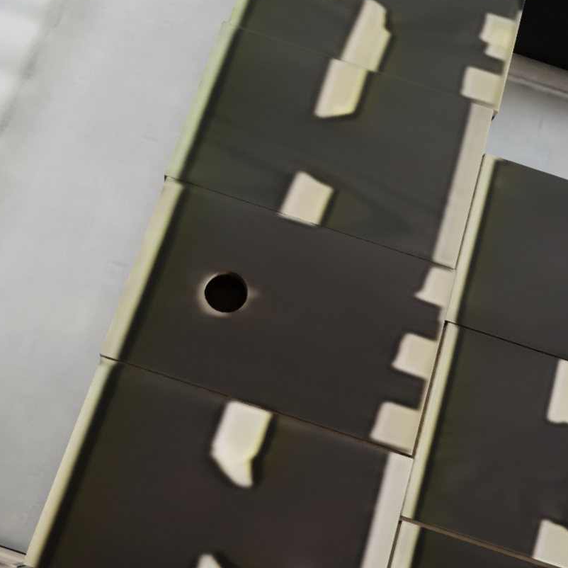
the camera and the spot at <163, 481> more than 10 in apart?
Yes.
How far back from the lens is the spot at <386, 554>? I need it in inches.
About 20.5 in.
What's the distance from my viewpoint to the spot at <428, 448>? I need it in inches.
About 21.3 in.
